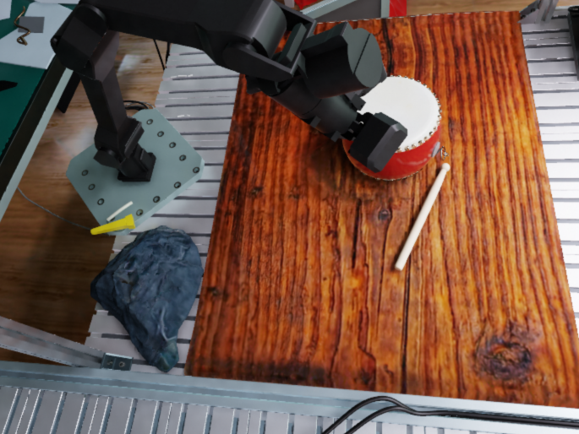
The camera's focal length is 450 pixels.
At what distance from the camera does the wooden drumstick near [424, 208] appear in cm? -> 78.0 centimeters
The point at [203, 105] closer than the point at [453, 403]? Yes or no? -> No
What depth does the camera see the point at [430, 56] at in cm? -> 95.6 centimeters
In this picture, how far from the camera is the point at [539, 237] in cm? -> 74.0 centimeters
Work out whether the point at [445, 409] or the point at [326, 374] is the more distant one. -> The point at [326, 374]
